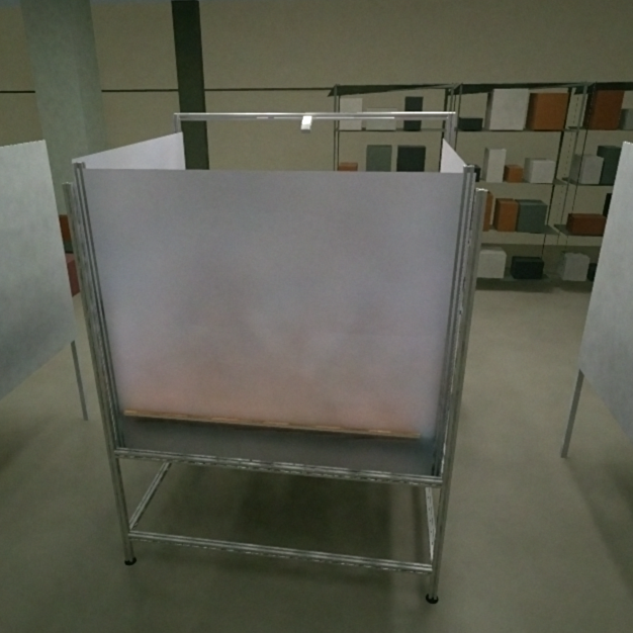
From where this photo was taken, how far away is the surface at (126,385), in metres?
About 2.10m.
Say the depth of the surface at (269,519). Give it in metres.
Close to 2.68m.
Camera-to-surface at (16,615) range, in metres?
About 2.15m from the camera.
Is the surface at (605,340) farther from the camera than the surface at (212,439), or is it the other way around?
The surface at (605,340) lies farther out.
Check whether the distance from the camera to the surface at (504,498) exceeds 1m. Reply YES or NO.
YES
